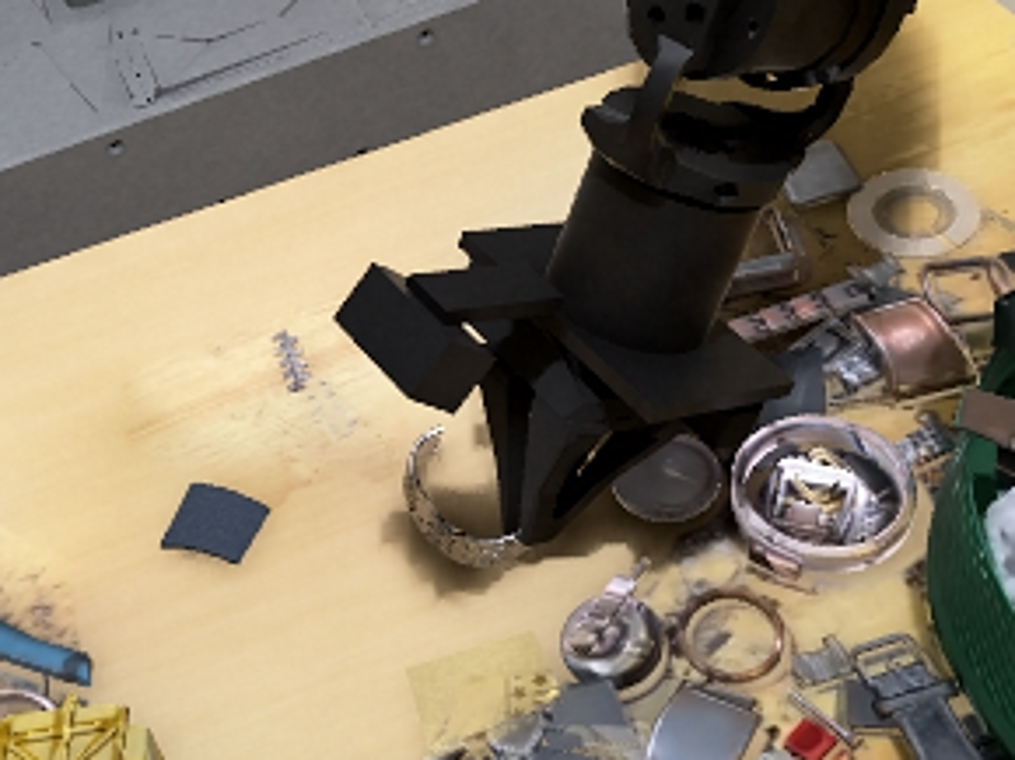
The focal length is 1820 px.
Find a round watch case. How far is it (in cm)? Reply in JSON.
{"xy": [848, 558], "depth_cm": 63.5}
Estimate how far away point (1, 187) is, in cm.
92.8
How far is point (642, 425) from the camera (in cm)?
60.6
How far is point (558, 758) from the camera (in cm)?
61.1
